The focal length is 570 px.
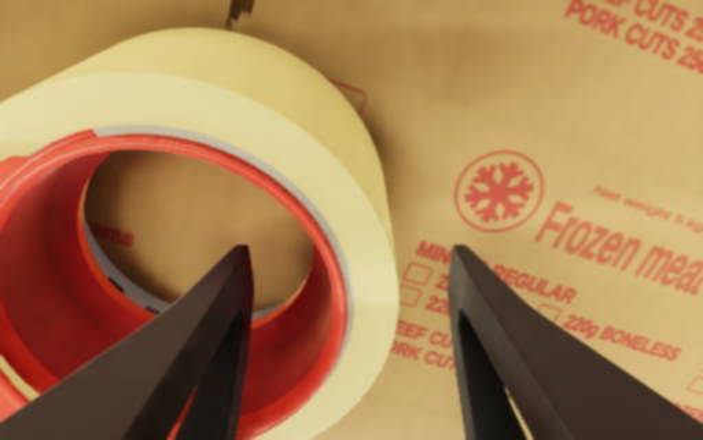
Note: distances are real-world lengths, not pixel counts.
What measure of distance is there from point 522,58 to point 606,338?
9.9cm

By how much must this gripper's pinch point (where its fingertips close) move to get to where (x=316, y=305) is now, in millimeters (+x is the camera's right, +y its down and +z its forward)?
(-9, 12, 13)

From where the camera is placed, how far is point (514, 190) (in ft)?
0.534

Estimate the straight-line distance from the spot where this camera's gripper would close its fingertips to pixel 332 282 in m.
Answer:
0.021

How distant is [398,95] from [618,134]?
0.201 feet

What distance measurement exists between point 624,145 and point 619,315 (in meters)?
0.059

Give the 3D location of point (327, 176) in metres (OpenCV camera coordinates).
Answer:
(-0.005, -0.008, 0.108)

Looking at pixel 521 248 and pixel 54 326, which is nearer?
pixel 54 326

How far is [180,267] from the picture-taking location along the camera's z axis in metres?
0.173

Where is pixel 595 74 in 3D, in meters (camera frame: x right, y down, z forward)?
(0.063, -0.038, 0.148)

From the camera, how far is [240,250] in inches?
4.95

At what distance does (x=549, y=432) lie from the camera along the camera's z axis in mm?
74

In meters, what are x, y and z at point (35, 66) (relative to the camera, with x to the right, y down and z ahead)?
(-0.081, -0.039, 0.146)

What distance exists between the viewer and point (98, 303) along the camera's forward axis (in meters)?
0.150

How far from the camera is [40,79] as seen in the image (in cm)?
14.7

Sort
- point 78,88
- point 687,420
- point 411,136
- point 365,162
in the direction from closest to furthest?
point 687,420 < point 78,88 < point 365,162 < point 411,136

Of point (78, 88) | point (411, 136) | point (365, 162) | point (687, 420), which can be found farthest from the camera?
point (411, 136)

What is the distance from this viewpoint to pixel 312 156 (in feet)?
0.347

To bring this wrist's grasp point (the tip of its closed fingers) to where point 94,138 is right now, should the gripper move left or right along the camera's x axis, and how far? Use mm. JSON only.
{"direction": "left", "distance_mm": 47}

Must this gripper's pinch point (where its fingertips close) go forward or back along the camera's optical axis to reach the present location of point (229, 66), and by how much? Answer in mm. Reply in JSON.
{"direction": "back", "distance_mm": 23}

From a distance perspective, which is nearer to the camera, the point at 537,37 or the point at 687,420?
the point at 687,420

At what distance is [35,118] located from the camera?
0.335ft

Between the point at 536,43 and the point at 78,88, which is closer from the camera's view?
the point at 78,88

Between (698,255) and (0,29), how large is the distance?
204mm

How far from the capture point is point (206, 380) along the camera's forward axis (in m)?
0.118

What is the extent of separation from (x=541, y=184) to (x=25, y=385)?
0.141m
